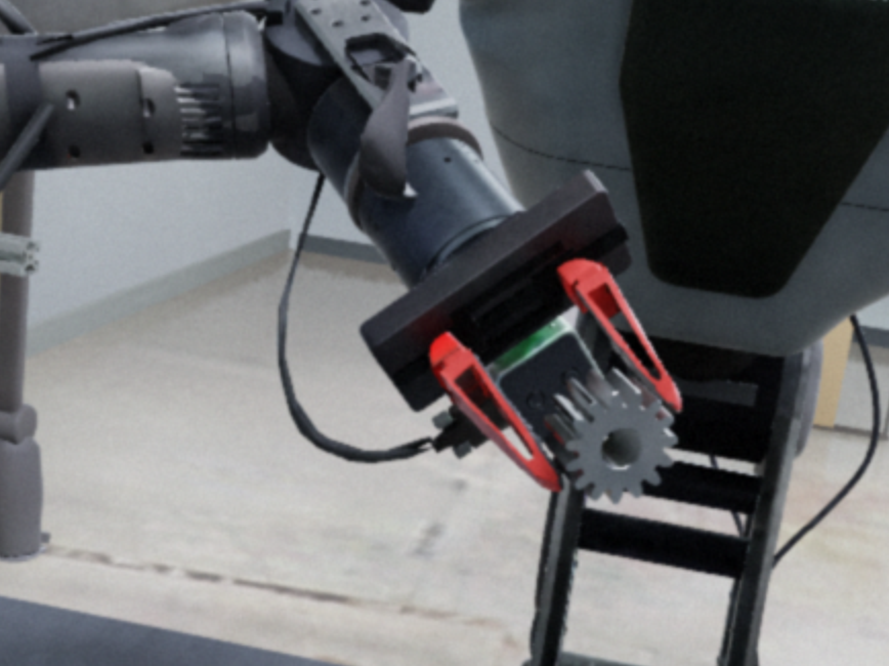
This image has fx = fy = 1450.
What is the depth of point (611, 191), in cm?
90.5
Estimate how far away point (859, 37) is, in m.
0.77
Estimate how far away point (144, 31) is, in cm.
61.6
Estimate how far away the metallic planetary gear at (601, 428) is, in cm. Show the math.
Real size: about 4.4 cm
Edge pixels: (569, 396), (657, 484)
Size in pixels = sqrt((657 - 569)^2 + (484 - 396)^2) = 124 px
Distance = focal length * real size / size in pixels = 1450 * 4.4 / 124 = 51.5 cm
